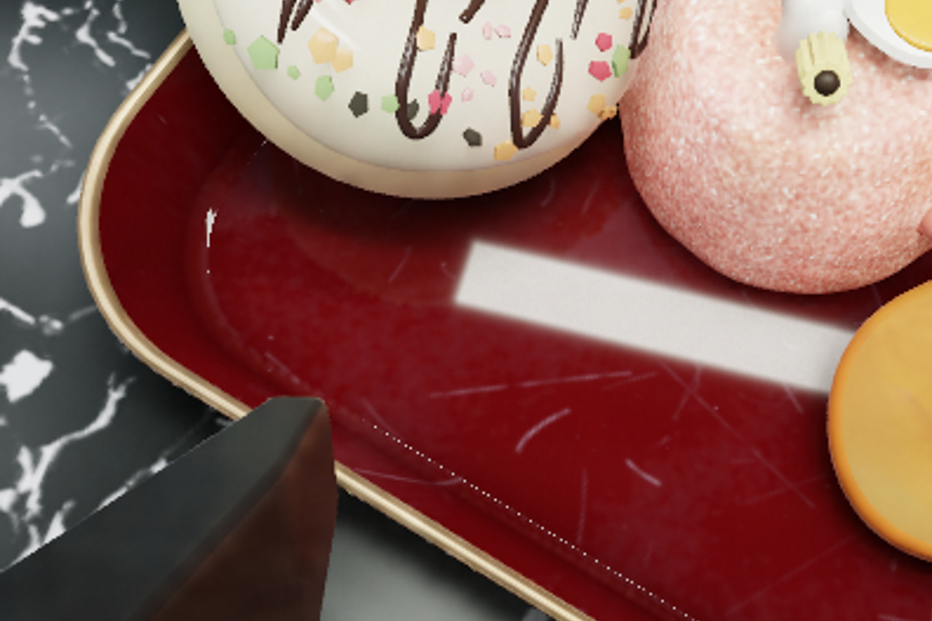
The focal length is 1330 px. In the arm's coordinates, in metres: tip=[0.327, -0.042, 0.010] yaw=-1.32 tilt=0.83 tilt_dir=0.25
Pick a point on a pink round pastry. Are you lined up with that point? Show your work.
Pink round pastry: pixel (813, 130)
Where the gripper would land if lowered straight down: (647, 604)
Offset right in the picture ≈ 0.021 m
Offset up in the picture ≈ 0.055 m
Picture right, in the arm's axes = (cos(yaw), sin(yaw)) = (cos(-1.32), sin(-1.32)) = (0.248, -0.969)
Picture up, in the arm's axes = (-sin(yaw), cos(yaw)) = (0.969, 0.248)
Move = offset right × picture right + offset up × picture up = 0.021 × (0.248, -0.969) + 0.055 × (0.969, 0.248) = (0.059, -0.007) m
New position = tip + move = (0.327, -0.042) + (0.059, -0.007) = (0.386, -0.049) m
Distance to move = √(0.059² + (-0.007)²) = 0.059 m
Lined up (within 0.02 m)? 0.059 ≥ 0.02, so no
